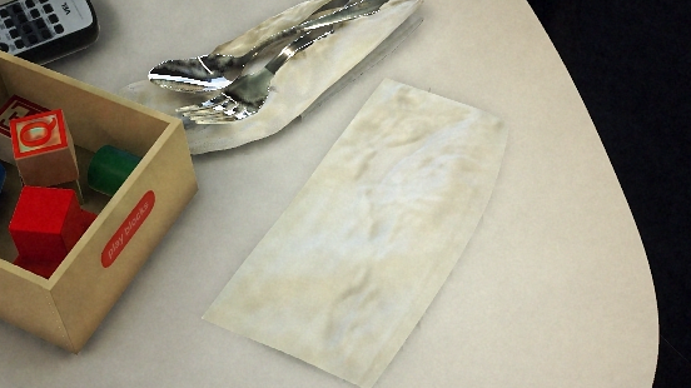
Checking: how far is the letter block at [46, 144] from the metal cutlery at [199, 76], in centimetres? Format: JSON
=> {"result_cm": 13.5}
What's the distance to the steel fork at [248, 85] from the camera position, in centimetres? Format: JSON
=> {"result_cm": 86.0}
I want to know how far pixel [453, 60] is from the camera. Use centimetres. Format: JSON
=> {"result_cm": 87.2}
Work out how far the steel fork at [248, 85] is from the cream paper towel at [403, 224]. Use centimetres. Format: JSON
=> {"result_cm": 14.5}
What's the camera's distance to the letter block at [46, 144], in centimetres? Format: JSON
=> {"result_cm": 76.5}
Find the depth of the metal cutlery at [199, 76]. Use centimetres. Format: JSON
=> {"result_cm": 86.9}
